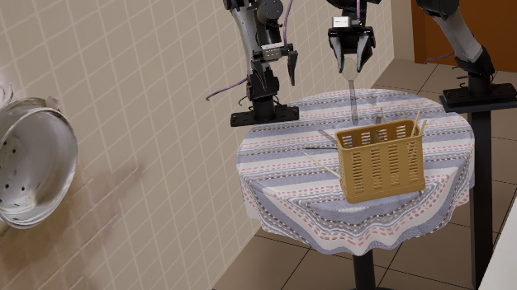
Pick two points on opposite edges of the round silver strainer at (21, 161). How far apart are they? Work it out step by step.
Physical size ≈ 30.2 cm
Edge pixels: (1, 221), (43, 99)
Apparent size = √((43 - 1)² + (221 - 99)²) = 129 px
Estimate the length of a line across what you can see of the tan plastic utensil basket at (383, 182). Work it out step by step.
Physical size ≈ 19.9 cm
Edge pixels: (339, 168), (422, 153)
Apparent size = √((422 - 339)² + (168 - 153)²) = 84 px
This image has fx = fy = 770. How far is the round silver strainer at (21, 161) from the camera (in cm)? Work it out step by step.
Distance = focal length × physical size / apparent size = 770 × 30.2 / 129 = 180.3 cm
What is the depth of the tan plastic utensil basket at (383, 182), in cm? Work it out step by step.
Distance = focal length × physical size / apparent size = 770 × 19.9 / 84 = 182.4 cm
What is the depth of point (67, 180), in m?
1.861
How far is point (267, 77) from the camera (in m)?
2.143
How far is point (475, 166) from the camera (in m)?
2.275
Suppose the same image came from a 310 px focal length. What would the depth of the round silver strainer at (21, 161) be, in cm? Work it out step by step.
Distance = focal length × physical size / apparent size = 310 × 30.2 / 129 = 72.6 cm
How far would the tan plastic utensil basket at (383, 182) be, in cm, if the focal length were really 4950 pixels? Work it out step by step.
Distance = focal length × physical size / apparent size = 4950 × 19.9 / 84 = 1172.7 cm
